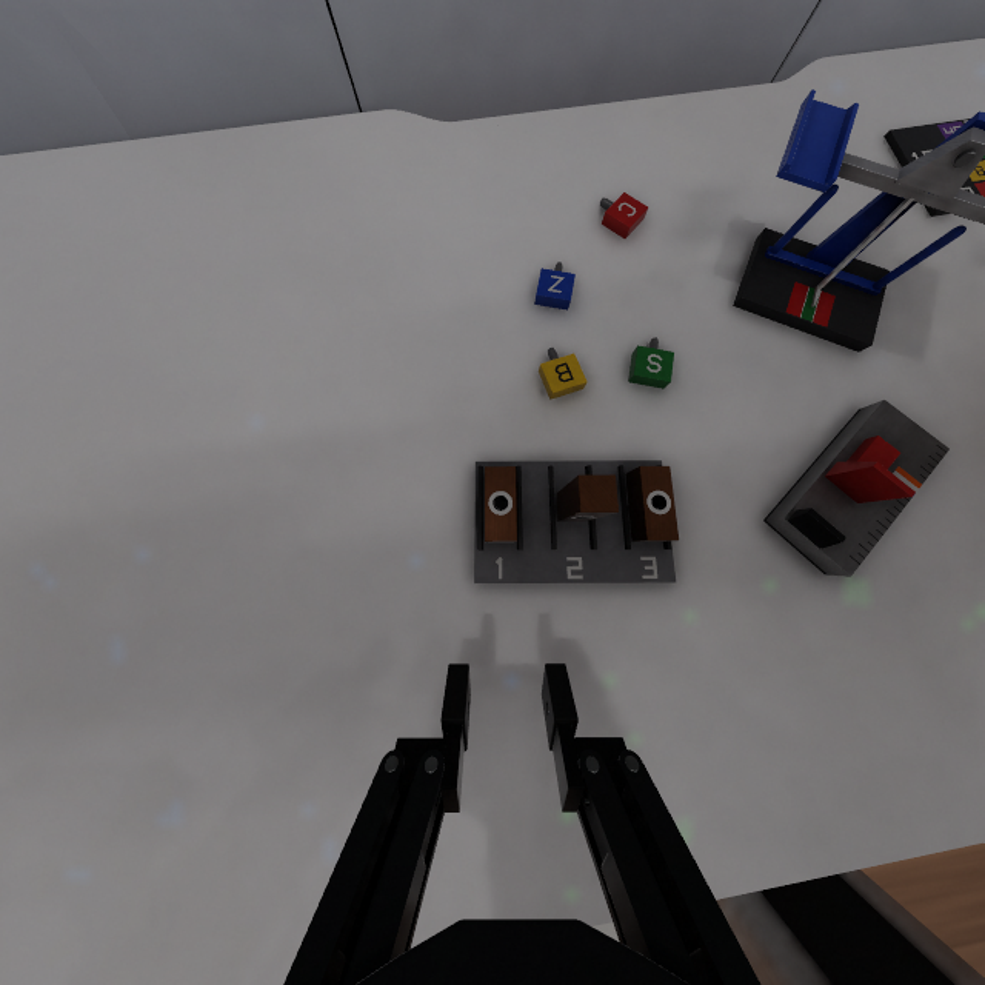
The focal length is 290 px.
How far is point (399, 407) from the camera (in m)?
0.20
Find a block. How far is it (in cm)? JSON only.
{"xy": [504, 502], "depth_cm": 17.9}
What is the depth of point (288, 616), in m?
0.18
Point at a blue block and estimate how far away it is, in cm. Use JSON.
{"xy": [557, 285], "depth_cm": 21.3}
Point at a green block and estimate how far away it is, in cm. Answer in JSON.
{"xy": [644, 357], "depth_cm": 20.2}
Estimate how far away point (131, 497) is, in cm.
19.3
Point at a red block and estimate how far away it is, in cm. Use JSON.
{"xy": [621, 222], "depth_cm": 22.4}
